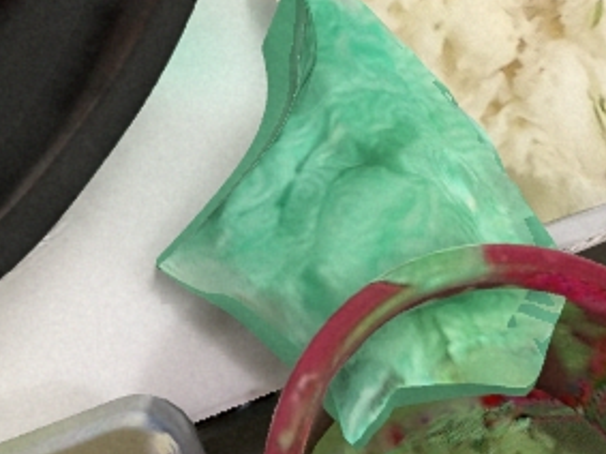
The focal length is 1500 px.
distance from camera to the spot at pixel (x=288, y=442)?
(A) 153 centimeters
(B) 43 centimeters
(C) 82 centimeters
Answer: B
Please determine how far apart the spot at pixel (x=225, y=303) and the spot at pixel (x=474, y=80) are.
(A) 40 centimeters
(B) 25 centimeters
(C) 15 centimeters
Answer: C
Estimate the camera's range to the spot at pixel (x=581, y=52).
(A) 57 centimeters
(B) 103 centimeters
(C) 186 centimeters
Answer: A
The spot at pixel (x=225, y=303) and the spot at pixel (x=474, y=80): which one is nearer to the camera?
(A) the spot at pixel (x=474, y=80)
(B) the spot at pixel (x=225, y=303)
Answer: B
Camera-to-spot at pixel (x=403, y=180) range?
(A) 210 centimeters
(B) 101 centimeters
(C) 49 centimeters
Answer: C
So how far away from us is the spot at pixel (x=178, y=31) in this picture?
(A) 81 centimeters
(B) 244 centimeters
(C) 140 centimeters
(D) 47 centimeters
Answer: D
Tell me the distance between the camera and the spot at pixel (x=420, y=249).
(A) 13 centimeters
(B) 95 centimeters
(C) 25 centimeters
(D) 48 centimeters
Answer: D
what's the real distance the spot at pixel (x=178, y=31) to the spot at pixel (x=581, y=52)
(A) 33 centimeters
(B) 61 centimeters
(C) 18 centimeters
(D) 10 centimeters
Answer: C
